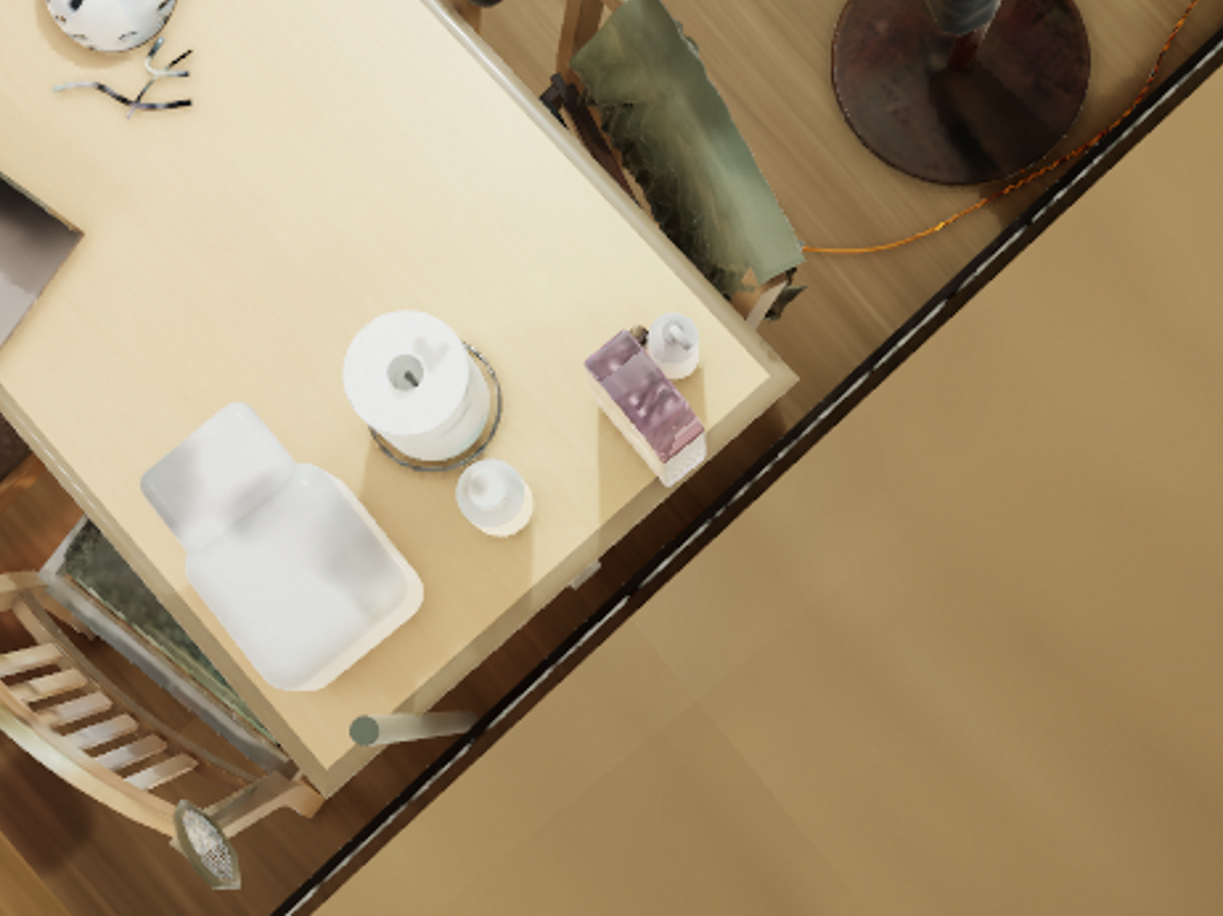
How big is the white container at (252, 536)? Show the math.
True span ≈ 31.6 cm
Edge pixels: (190, 436), (362, 654)
Apparent span = √((362 - 190)² + (654 - 436)²) = 278 px
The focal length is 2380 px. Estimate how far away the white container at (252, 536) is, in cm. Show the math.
Depth = focal length × true span / apparent span = 2380 × 31.6 / 278 = 270.5 cm
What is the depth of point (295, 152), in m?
2.980
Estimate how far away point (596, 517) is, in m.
2.862
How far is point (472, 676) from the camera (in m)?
3.621
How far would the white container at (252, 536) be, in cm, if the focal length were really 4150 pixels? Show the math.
Depth = focal length × true span / apparent span = 4150 × 31.6 / 278 = 471.7 cm
